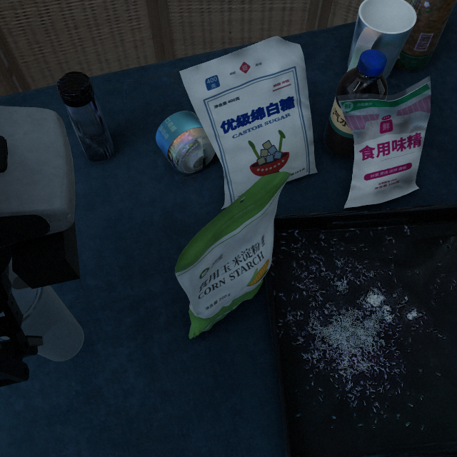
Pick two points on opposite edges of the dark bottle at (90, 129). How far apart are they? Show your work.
Actual size ≈ 4.1 cm
Endpoints: (77, 134), (106, 124)
Size in pixels = √((106 − 77)² + (134 − 124)²) = 31 px
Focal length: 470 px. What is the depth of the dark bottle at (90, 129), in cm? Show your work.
Distance = focal length × actual size / size in pixels = 470 × 4.1 / 31 = 62.2 cm
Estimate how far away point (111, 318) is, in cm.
53.8
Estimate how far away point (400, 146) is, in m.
0.55
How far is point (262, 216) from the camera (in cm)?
43.5
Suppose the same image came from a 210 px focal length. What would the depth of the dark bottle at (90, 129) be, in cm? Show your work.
Distance = focal length × actual size / size in pixels = 210 × 4.1 / 31 = 27.8 cm
